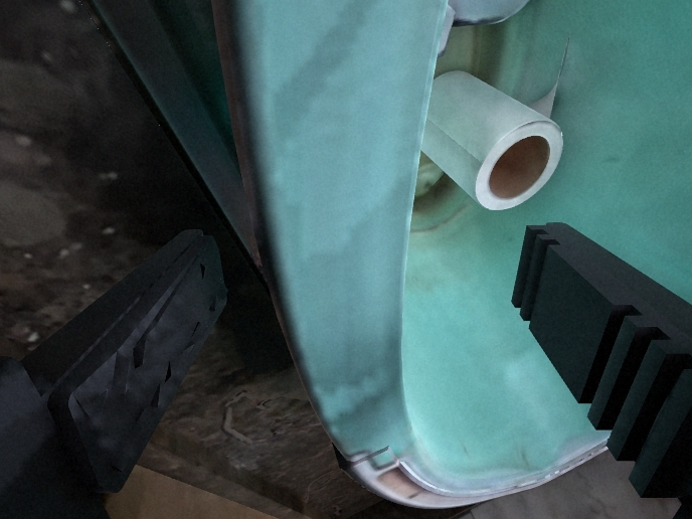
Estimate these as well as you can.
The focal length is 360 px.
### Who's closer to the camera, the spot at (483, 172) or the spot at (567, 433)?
The spot at (483, 172)

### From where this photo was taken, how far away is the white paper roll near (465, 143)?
About 245 millimeters

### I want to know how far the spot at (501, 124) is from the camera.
About 228 millimeters

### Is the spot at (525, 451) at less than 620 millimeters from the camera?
Yes

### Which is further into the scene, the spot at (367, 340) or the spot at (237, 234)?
The spot at (237, 234)

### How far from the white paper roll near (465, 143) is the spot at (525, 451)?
About 220 millimeters

